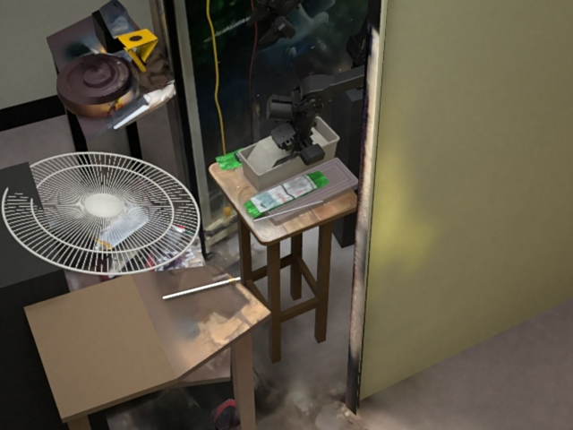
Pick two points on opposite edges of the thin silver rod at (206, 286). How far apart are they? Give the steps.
Actual size ≈ 18.9 cm
Edges: (162, 297), (240, 278)
Size in the image = √((240 - 162)² + (297 - 278)²) = 80 px
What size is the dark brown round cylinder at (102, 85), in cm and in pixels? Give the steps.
Actual size ≈ 22.6 cm
Edges: (56, 85), (138, 85)
Size in the image = 138 - 56 = 82 px
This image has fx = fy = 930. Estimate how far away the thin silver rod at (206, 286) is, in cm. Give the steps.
Depth = focal length · actual size / size in the image = 930 · 18.9 / 80 = 219.7 cm
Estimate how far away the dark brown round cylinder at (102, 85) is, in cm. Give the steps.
Depth = focal length · actual size / size in the image = 930 · 22.6 / 82 = 256.3 cm
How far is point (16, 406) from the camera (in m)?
2.466
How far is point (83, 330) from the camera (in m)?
2.144
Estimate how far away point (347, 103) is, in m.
2.919
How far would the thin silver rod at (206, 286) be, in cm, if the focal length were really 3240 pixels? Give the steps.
Depth = focal length · actual size / size in the image = 3240 · 18.9 / 80 = 765.4 cm
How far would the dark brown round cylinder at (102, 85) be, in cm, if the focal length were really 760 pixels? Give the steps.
Depth = focal length · actual size / size in the image = 760 · 22.6 / 82 = 209.5 cm
